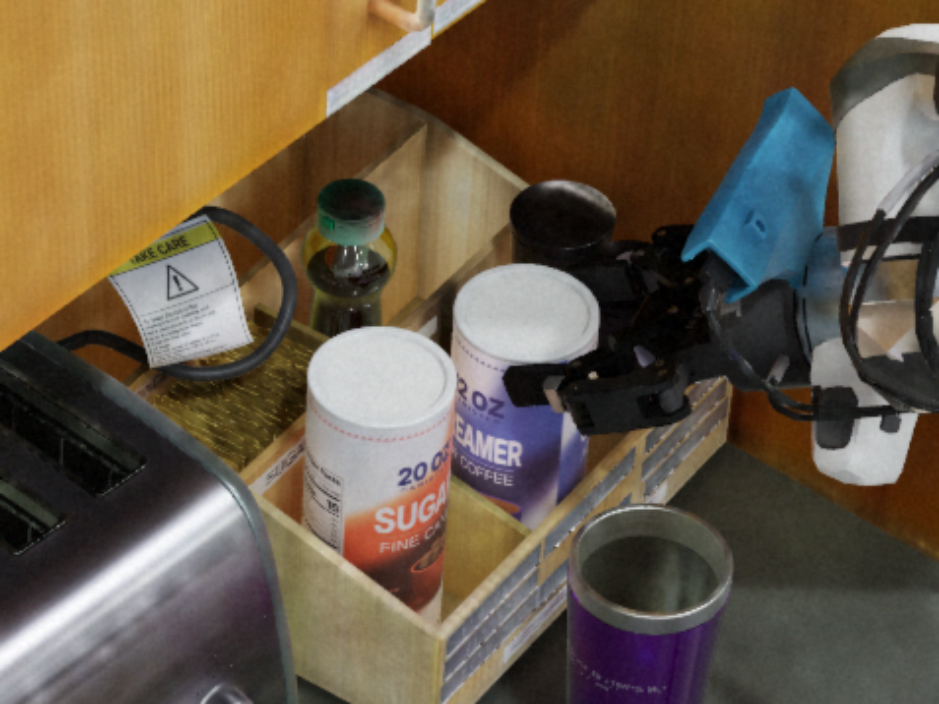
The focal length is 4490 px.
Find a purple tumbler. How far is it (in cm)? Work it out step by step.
Position in the image: (670, 571)
Endpoints: (567, 658), (714, 660)
Size in pixels = √((714 − 567)² + (660 − 658)²) = 147 px
True size ≈ 7.5 cm
Depth = focal length × true size / size in pixels = 4490 × 7.5 / 147 = 229.1 cm
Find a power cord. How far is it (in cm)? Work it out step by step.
Position in the image: (174, 305)
Endpoints: (150, 367), (257, 226)
Size in pixels = √((257 − 150)² + (367 − 226)²) = 177 px
True size ≈ 9.3 cm
Depth = focal length × true size / size in pixels = 4490 × 9.3 / 177 = 235.9 cm
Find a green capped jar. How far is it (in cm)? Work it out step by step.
Position in the image: (339, 276)
Endpoints: (301, 263), (397, 250)
Size in pixels = √((397 − 301)² + (263 − 250)²) = 97 px
True size ≈ 5.2 cm
Depth = focal length × true size / size in pixels = 4490 × 5.2 / 97 = 240.7 cm
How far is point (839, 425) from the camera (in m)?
2.225
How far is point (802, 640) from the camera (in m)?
2.450
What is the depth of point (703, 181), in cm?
245.8
